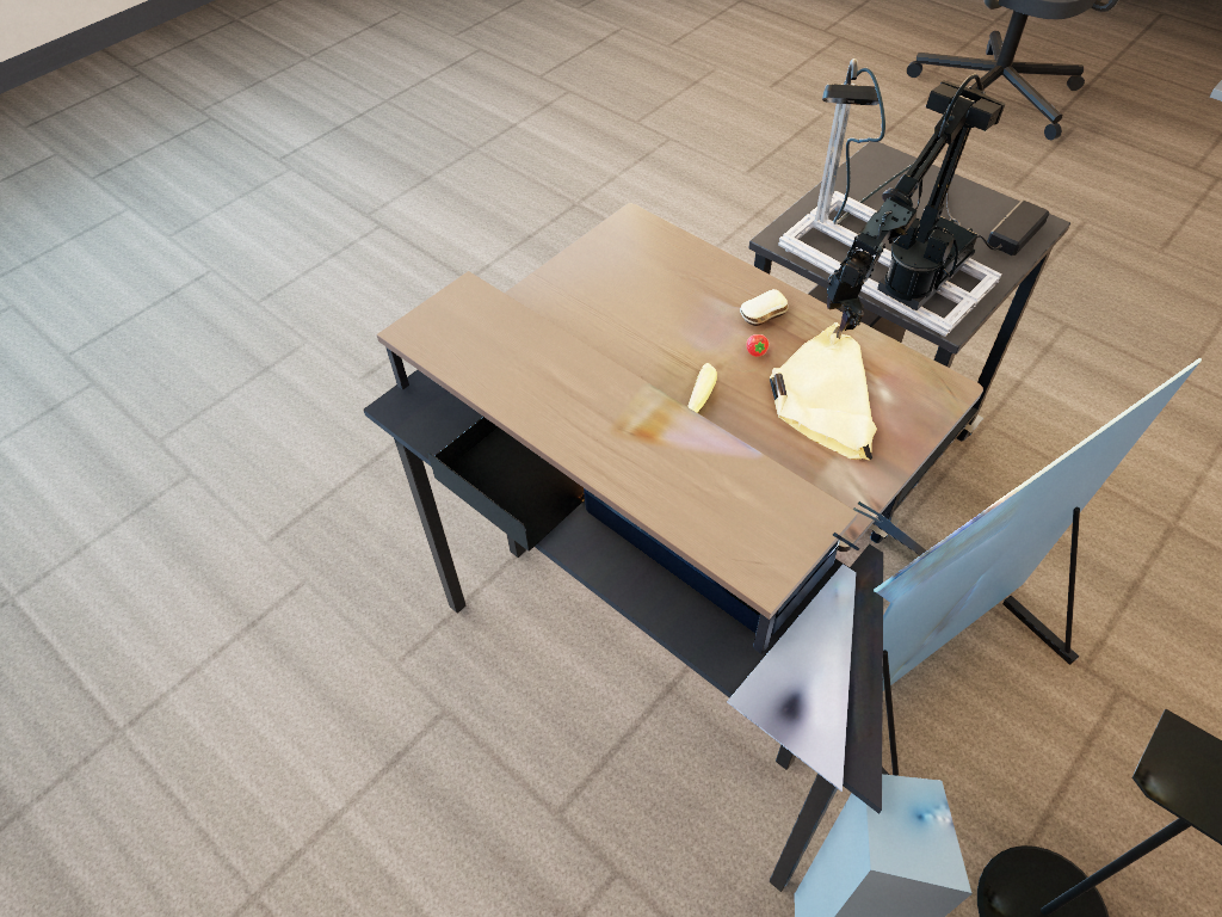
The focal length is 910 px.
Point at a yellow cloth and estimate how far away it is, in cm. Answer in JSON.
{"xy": [834, 368], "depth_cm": 156.9}
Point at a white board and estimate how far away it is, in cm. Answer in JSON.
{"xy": [797, 670], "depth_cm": 127.2}
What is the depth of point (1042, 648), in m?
2.06
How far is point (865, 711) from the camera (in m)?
1.24
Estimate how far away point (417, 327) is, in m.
1.53
